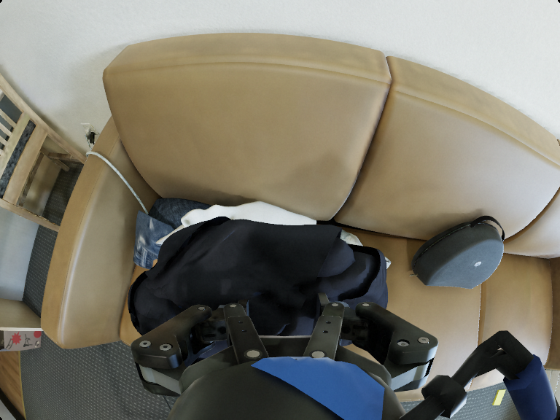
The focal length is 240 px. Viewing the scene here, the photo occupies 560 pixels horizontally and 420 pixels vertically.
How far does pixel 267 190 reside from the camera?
1.798 ft

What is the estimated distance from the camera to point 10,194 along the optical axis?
59.8 cm

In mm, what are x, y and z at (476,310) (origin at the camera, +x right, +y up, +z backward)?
(662, -340, -566)

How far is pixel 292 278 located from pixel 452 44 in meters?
0.511

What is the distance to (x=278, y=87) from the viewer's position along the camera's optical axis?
35.9cm

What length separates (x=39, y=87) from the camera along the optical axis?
540mm

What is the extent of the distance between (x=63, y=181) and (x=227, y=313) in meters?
2.000

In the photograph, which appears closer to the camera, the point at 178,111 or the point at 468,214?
the point at 178,111

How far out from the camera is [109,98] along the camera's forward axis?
0.413m

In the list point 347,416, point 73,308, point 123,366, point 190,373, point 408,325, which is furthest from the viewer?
point 123,366

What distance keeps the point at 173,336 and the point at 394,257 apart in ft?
2.259

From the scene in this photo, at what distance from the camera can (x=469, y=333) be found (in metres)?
0.531

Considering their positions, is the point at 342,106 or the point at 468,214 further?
the point at 468,214

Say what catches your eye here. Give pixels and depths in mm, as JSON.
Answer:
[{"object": "dark grey case", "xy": [459, 254], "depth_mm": 447}, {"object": "wooden chair", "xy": [9, 199], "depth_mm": 593}]

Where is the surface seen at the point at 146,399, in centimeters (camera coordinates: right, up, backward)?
(-69.5, -99.2, -83.5)

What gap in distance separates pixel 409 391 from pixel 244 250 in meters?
0.718

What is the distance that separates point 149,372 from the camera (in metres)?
0.077

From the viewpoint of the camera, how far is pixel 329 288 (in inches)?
6.34
